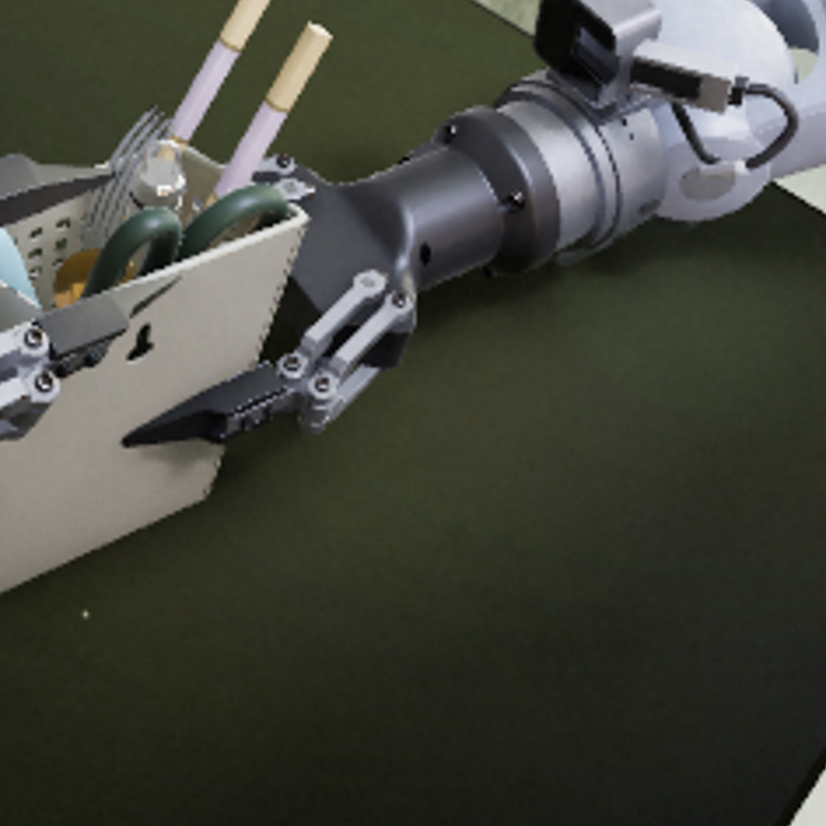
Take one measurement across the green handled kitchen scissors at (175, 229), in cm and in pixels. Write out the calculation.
Actual size ≈ 6.6 cm
Endpoints: (94, 261), (282, 189)
Apparent size = √((282 - 94)² + (261 - 189)²) = 201 px
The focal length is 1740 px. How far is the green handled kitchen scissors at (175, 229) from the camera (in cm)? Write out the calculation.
Distance = focal length × actual size / apparent size = 1740 × 6.6 / 201 = 57.1 cm
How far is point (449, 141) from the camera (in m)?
0.695
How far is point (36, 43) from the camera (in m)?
0.850
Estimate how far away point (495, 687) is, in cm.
64.2
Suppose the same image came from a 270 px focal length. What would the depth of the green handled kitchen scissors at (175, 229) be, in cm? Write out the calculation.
Distance = focal length × actual size / apparent size = 270 × 6.6 / 201 = 8.9 cm
